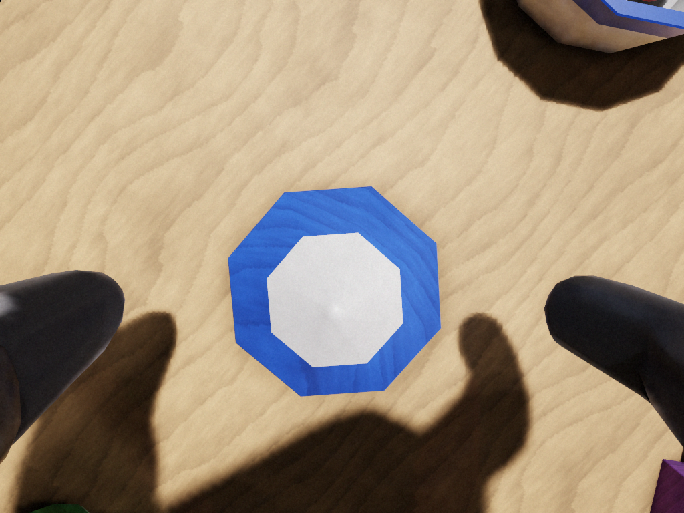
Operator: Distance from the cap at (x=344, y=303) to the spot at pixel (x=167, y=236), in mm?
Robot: 53 millimetres.
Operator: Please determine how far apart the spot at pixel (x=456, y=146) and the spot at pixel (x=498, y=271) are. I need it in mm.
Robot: 29 millimetres.
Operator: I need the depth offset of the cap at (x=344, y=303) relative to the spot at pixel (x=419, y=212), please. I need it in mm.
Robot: -35 millimetres.
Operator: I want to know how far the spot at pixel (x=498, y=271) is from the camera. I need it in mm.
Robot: 130 millimetres.
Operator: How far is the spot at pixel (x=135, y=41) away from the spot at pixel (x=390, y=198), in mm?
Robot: 62 millimetres.
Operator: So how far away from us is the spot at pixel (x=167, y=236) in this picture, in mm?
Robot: 128 millimetres.
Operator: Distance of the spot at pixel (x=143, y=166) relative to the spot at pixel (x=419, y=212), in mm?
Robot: 60 millimetres.
